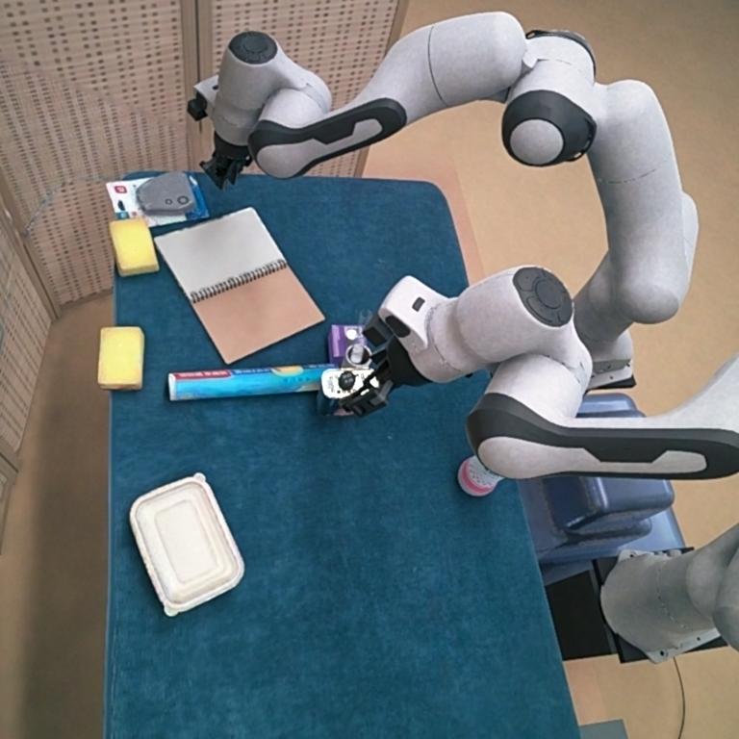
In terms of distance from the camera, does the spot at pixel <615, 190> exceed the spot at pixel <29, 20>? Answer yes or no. No.
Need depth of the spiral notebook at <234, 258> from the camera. Approximately 50.7 inches.
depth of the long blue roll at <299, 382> Approximately 45.8 inches.
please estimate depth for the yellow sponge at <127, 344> Approximately 44.8 inches.
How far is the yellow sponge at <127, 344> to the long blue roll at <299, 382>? Approximately 12.1 inches.
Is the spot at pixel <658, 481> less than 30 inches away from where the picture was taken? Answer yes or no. No.
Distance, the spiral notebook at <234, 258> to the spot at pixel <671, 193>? Approximately 30.9 inches.
